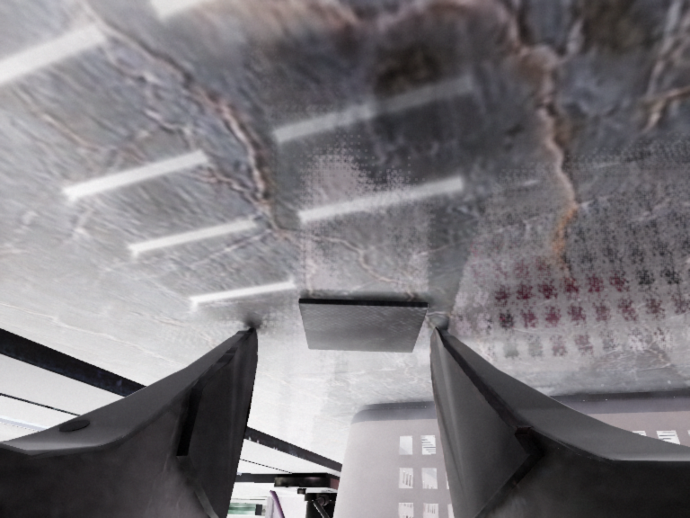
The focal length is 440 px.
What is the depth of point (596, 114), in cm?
6.8
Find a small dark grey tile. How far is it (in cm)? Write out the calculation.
Position in the image: (341, 320)
Edge pixels: (302, 323), (421, 327)
Apparent size = √((421 − 302)² + (327 − 323)²) = 119 px
Actual size ≈ 3.6 cm
Distance = focal length × actual size / apparent size = 440 × 3.6 / 119 = 13.3 cm
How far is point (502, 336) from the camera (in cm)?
14.5
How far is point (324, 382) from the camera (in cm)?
19.9
